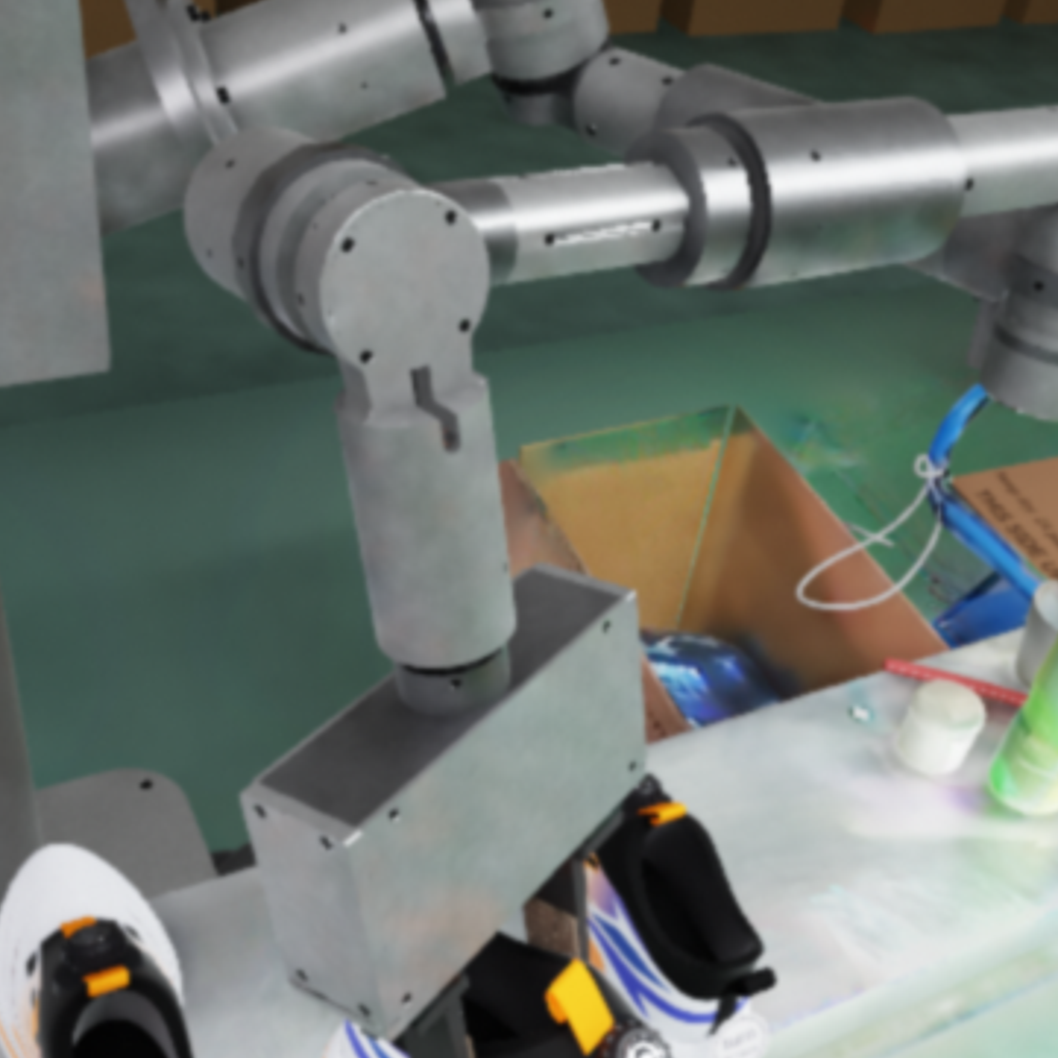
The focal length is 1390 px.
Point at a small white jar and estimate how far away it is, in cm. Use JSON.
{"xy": [942, 704], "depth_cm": 99.6}
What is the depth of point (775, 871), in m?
0.924
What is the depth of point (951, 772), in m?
1.018
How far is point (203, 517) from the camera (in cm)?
227.2
